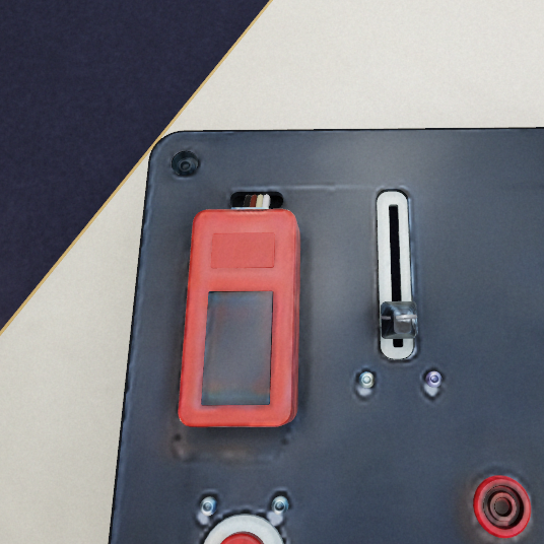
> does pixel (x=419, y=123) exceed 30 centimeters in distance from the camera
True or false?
false
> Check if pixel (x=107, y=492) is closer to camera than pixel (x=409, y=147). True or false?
false
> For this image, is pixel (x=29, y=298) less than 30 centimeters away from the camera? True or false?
true
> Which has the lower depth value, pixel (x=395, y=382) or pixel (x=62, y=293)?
pixel (x=395, y=382)
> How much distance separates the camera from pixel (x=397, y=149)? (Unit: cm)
13.8
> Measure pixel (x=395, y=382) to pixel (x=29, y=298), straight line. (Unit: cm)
16.6
